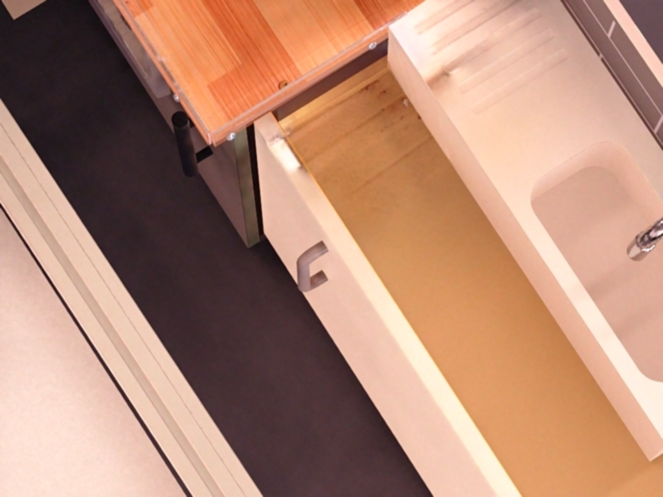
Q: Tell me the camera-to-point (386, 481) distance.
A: 2.36 m
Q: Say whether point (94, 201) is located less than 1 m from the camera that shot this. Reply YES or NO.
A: NO
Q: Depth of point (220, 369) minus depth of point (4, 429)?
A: 0.49 m
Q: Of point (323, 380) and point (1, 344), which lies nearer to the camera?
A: point (1, 344)
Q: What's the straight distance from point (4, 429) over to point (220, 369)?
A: 0.51 m
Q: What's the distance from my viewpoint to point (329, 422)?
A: 2.37 m
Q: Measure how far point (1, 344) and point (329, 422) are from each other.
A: 0.53 m
